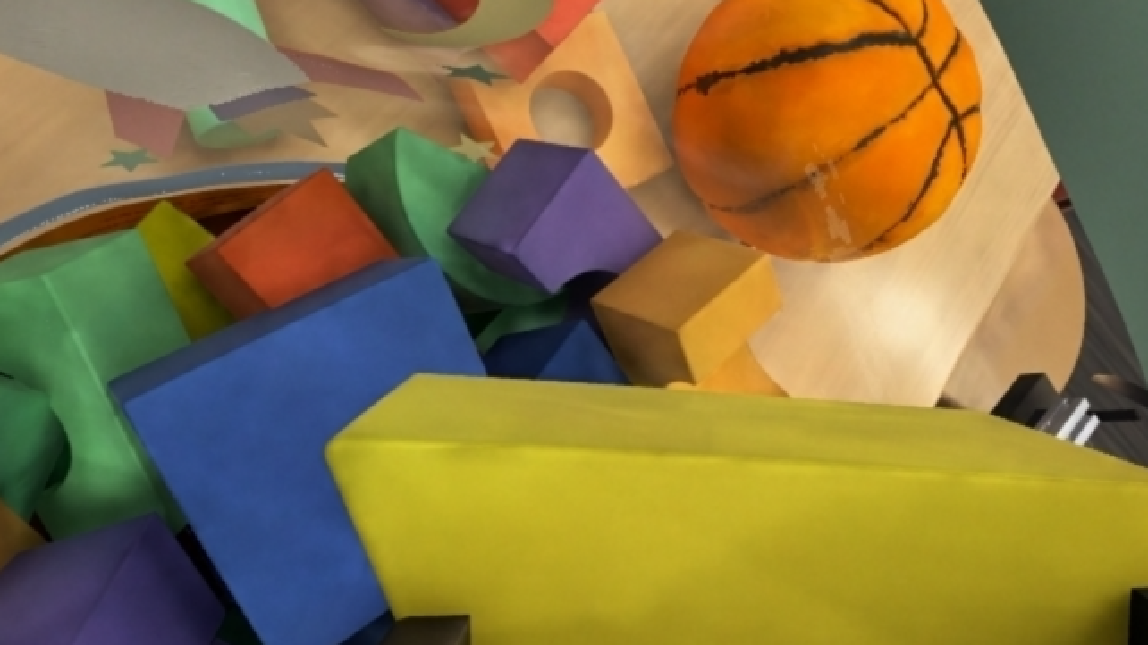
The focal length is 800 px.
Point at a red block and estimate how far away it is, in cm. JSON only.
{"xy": [267, 272], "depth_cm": 21.0}
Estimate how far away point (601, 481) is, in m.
0.06
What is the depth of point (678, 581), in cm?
6.4
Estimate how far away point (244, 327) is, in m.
0.20
